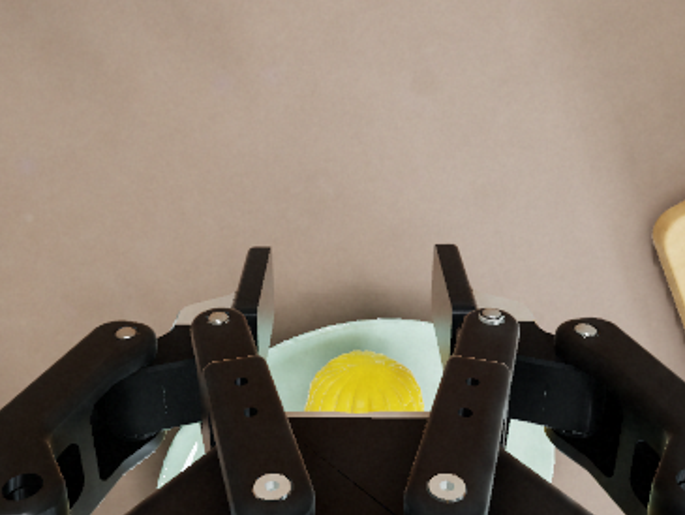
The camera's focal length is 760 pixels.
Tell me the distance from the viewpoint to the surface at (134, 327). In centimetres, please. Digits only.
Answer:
16.0
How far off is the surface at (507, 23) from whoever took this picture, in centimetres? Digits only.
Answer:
29.1
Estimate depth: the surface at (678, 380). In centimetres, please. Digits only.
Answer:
14.1
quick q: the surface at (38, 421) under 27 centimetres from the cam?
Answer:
Yes
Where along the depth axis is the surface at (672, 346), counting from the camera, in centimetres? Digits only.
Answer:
37.7
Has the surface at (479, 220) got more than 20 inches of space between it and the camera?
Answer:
No
